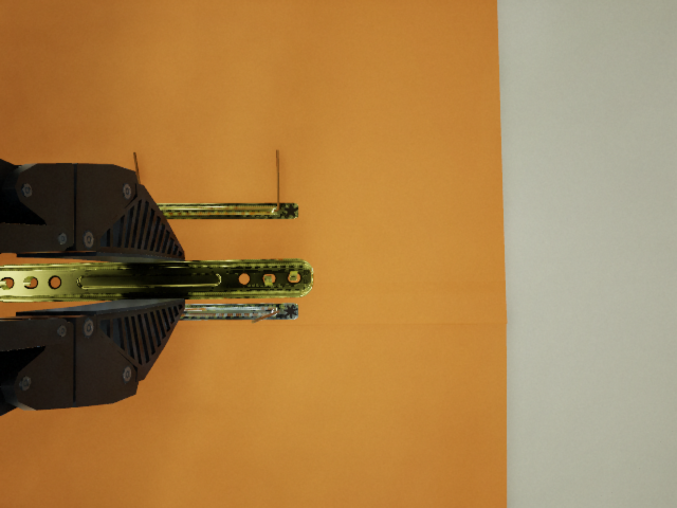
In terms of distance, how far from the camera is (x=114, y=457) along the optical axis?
28.3 cm

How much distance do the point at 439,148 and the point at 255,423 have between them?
7.53 inches

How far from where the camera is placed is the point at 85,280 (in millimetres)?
205

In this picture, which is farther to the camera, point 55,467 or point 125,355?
point 55,467

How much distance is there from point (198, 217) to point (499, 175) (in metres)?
0.177

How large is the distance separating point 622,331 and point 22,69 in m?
0.387

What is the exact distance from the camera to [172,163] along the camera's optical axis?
0.289 meters

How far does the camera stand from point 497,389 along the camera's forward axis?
272mm

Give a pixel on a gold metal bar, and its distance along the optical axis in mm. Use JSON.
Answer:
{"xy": [84, 282], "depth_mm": 205}

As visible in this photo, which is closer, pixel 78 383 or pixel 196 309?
pixel 78 383

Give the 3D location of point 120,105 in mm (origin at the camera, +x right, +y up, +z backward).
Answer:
(-132, 90, -292)

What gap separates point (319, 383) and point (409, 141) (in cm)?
14.9

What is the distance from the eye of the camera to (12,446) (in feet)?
0.940

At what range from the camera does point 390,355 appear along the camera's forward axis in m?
0.276

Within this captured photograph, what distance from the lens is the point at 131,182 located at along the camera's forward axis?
0.162 meters

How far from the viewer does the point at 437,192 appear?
0.915ft

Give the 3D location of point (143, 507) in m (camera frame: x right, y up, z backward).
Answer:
(-0.113, -0.147, -0.280)
